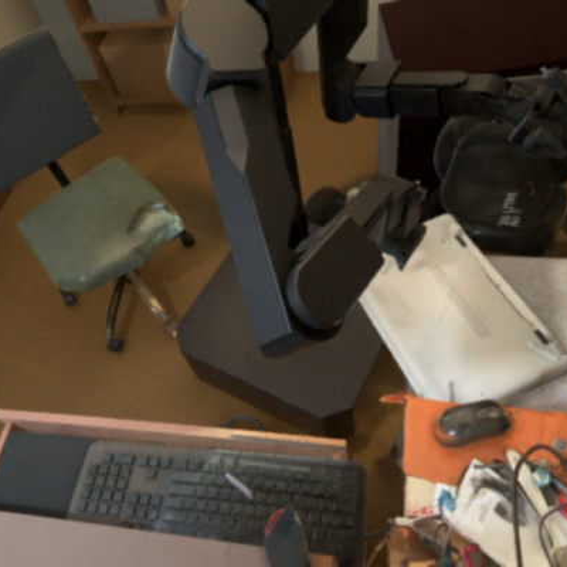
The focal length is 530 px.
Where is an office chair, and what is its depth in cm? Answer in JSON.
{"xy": [2, 126], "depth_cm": 159.3}
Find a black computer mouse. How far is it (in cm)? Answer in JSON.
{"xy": [464, 418], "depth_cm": 69.7}
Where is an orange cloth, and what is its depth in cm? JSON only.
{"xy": [444, 464], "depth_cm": 69.6}
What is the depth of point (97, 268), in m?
1.62
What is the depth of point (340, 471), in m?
0.79
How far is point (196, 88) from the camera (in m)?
0.70
